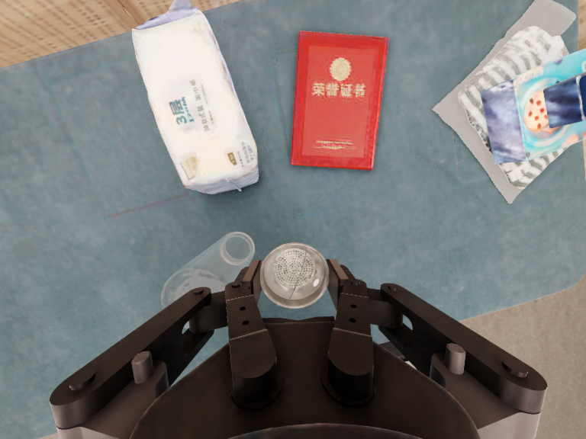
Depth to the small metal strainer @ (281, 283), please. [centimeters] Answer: 15.7
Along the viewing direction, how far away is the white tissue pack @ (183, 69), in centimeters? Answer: 24.6
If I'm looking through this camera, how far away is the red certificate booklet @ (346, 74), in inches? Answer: 13.1
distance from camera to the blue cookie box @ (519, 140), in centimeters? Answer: 31.6
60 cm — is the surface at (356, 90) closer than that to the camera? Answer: yes
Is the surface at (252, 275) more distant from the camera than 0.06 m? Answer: yes
